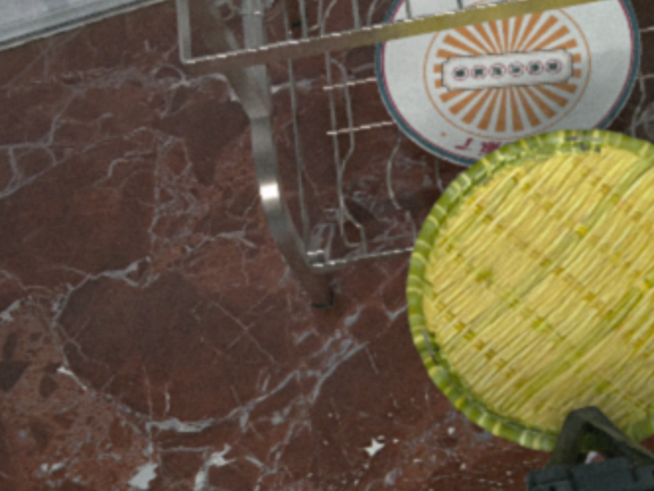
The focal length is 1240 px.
From the camera, how far is the yellow plate located at (653, 288)?
a) 107.5 cm
b) 65.1 cm
Answer: b
Distance of the yellow plate located at (653, 288) relative to pixel (197, 413)?
a) 34.1 cm
b) 23.4 cm
c) 16.0 cm
d) 49.9 cm
Answer: a
What's the distance to pixel (558, 275) from the camera position?
a) 66.9 cm
b) 15.9 cm
c) 41.5 cm
d) 25.7 cm
Answer: a
Find the depth of pixel (410, 44).
a) 132.8 cm
b) 84.6 cm
Answer: b
Give the depth of pixel (197, 413) relative to the camera.
a) 85.3 cm
b) 42.5 cm
Answer: a
